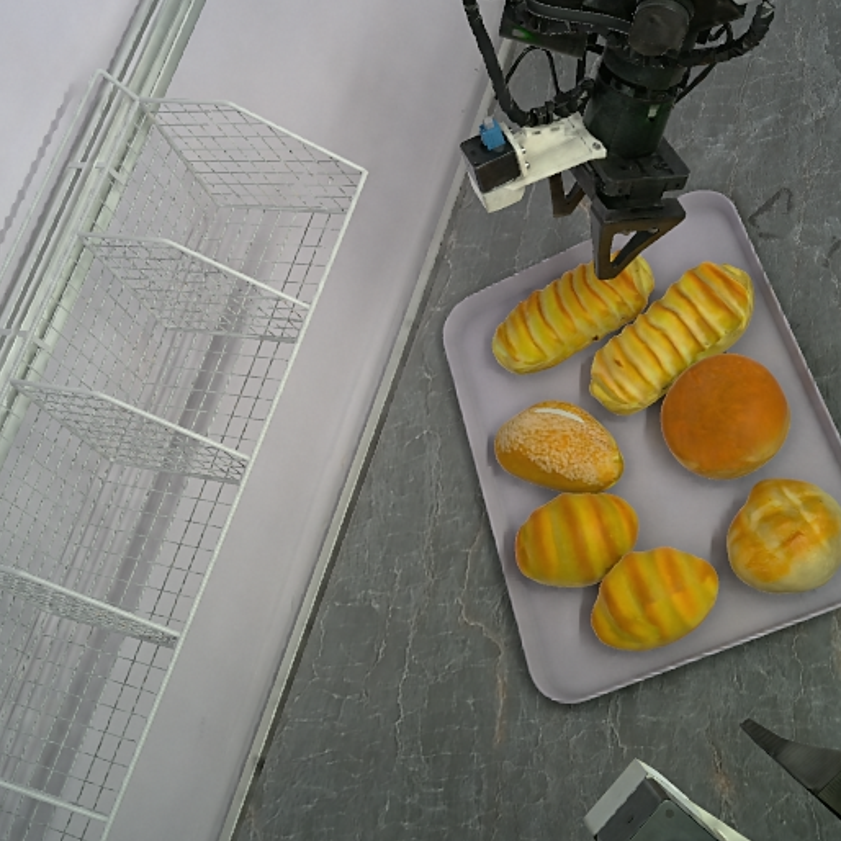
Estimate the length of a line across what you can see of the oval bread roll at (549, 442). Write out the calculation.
Actual size ≈ 10.9 cm
Edge pixels: (499, 428), (624, 464)
Size in pixels = √((624 - 499)² + (464 - 428)²) = 130 px
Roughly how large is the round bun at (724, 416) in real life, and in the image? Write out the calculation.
Actual size ≈ 9.2 cm
Edge pixels: (667, 445), (781, 388)
Size in pixels = √((781 - 667)² + (445 - 388)²) = 127 px
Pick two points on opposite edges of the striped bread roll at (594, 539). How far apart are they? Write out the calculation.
Actual size ≈ 9.1 cm
Edge pixels: (515, 539), (638, 539)
Size in pixels = 638 - 515 = 123 px
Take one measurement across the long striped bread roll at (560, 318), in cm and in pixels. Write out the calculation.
Actual size ≈ 14.6 cm
Edge pixels: (495, 357), (649, 266)
Size in pixels = √((649 - 495)² + (357 - 266)²) = 179 px
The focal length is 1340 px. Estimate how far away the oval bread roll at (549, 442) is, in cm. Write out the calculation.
Depth = focal length · actual size / size in pixels = 1340 · 10.9 / 130 = 112.4 cm
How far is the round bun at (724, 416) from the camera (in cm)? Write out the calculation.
Depth = focal length · actual size / size in pixels = 1340 · 9.2 / 127 = 97.1 cm
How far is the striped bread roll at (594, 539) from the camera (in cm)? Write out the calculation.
Depth = focal length · actual size / size in pixels = 1340 · 9.1 / 123 = 99.1 cm
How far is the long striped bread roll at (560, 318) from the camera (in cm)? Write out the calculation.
Depth = focal length · actual size / size in pixels = 1340 · 14.6 / 179 = 109.3 cm
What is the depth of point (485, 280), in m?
1.195
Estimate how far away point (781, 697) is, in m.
0.908
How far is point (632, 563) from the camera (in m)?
0.947
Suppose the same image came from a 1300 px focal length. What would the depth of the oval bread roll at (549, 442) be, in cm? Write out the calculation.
Depth = focal length · actual size / size in pixels = 1300 · 10.9 / 130 = 109.0 cm
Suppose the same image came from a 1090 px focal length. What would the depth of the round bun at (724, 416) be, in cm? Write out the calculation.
Depth = focal length · actual size / size in pixels = 1090 · 9.2 / 127 = 79.0 cm
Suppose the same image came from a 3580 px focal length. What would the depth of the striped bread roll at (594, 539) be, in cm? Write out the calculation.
Depth = focal length · actual size / size in pixels = 3580 · 9.1 / 123 = 264.9 cm
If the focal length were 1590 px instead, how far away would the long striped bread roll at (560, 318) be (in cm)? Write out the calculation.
Depth = focal length · actual size / size in pixels = 1590 · 14.6 / 179 = 129.7 cm
